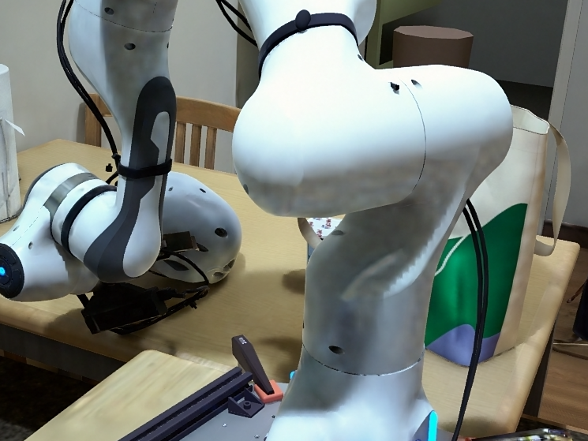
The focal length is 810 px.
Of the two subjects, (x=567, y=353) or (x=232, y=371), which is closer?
(x=232, y=371)

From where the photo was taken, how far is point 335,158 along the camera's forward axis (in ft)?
1.889

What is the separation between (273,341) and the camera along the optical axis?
3.968ft

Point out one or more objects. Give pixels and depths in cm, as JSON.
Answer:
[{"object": "chair", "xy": [226, 113], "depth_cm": 208.6}]

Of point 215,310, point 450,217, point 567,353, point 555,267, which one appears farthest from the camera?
point 567,353

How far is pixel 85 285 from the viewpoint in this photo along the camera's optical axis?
3.532 ft

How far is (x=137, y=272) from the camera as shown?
38.87 inches

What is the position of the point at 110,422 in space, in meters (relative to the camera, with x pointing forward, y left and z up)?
(0.899, 0.202, -0.223)

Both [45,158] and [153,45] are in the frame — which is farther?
[45,158]

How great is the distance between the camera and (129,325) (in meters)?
1.214

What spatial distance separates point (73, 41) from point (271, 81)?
1.269 ft

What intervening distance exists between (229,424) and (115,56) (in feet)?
1.374

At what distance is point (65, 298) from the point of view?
130.9 cm

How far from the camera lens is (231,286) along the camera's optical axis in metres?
1.372

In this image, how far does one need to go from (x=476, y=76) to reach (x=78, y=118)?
1.677 metres

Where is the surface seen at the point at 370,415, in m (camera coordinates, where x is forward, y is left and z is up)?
(0.684, -0.065, -0.165)

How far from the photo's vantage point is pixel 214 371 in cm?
99.8

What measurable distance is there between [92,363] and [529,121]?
76.1 cm
